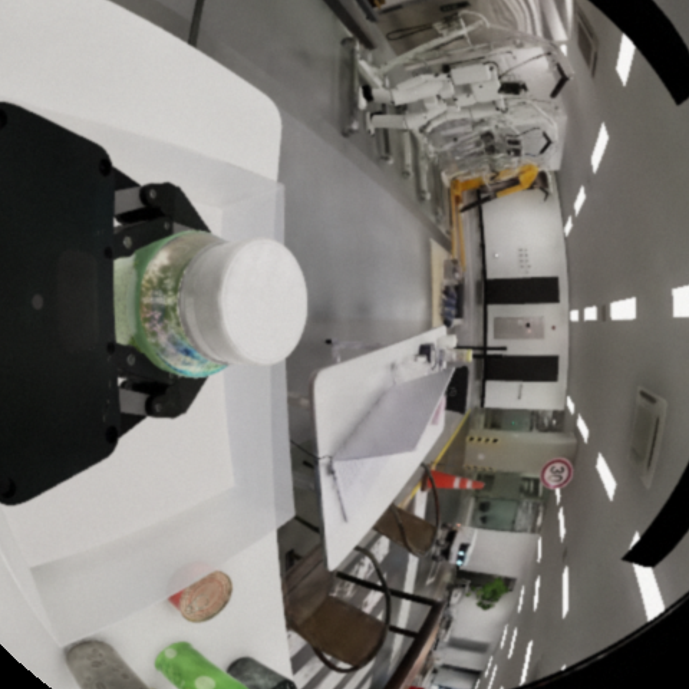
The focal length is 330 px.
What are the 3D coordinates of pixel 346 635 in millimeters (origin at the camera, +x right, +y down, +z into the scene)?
(20, 1378, 1149)

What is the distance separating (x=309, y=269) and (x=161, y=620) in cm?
169.3

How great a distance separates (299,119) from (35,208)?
1999 millimetres

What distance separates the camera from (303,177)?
65.66 inches

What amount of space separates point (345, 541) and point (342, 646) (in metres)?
0.846

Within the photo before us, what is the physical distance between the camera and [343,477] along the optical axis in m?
0.791

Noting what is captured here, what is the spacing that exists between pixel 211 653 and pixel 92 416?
508 millimetres

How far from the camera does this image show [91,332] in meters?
0.062

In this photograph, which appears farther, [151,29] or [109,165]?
[151,29]

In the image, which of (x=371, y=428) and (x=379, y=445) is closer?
(x=379, y=445)

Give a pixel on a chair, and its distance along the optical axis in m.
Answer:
[359,636], 1.146 m

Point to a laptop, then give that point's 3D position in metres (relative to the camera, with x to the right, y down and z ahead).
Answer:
(394,418), at (0.119, 0.180, 0.788)

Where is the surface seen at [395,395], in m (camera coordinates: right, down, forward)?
(0.143, 0.145, 0.925)

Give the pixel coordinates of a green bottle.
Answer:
(181, 643)

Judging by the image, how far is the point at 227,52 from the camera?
1.056 m

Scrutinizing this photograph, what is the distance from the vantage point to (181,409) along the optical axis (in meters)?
0.125

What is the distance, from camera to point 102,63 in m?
0.162

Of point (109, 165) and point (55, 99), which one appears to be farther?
point (55, 99)

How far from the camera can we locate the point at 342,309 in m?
2.099

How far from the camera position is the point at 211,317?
8.3cm
